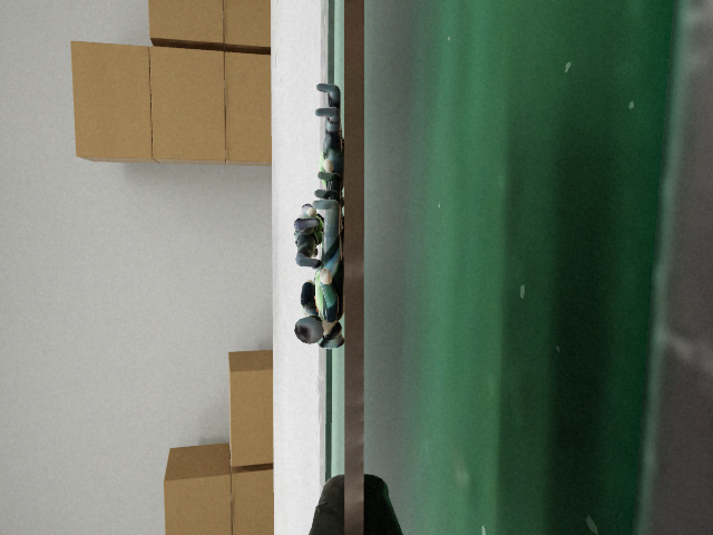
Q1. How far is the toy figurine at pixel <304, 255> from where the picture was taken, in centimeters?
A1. 12.1cm.

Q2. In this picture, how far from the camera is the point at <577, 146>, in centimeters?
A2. 13.8cm.

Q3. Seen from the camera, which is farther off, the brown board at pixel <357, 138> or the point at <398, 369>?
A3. The point at <398, 369>.

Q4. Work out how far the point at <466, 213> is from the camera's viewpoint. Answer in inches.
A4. 7.9in.

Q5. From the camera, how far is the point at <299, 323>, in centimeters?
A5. 12.6cm.

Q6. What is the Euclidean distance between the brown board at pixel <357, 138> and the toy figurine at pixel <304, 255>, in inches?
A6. 2.0in.

